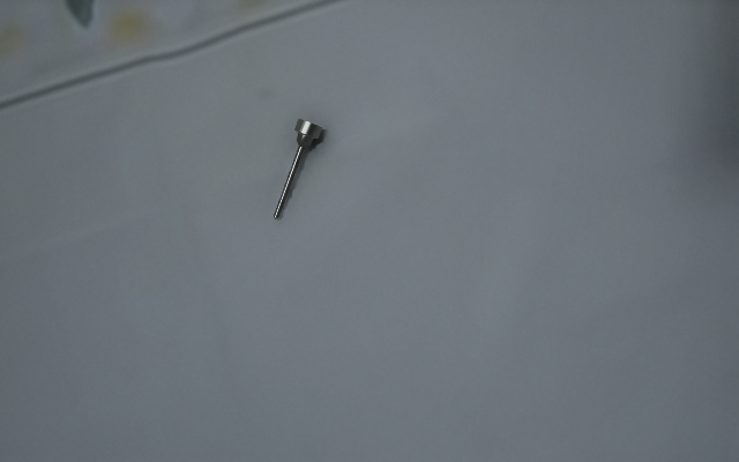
Can you tell how far the spot at [231, 135] is from the camera, in centimetres? A rough figure will do. -> Roughly 27 centimeters
What's the camera's distance to the spot at [404, 132], in centimetres? A rough figure will do. -> Roughly 26 centimeters
distance from camera to the spot at [401, 235], in centimetres? A rough figure will do. -> Roughly 25 centimeters
What distance separates the spot at [404, 132] from the spot at [295, 236], in centimetres? A rough figure will do. -> Roughly 5 centimeters
I want to know how far the spot at [32, 129] is from the camera. Use centimetres. A rough figure will do. -> Roughly 28 centimeters
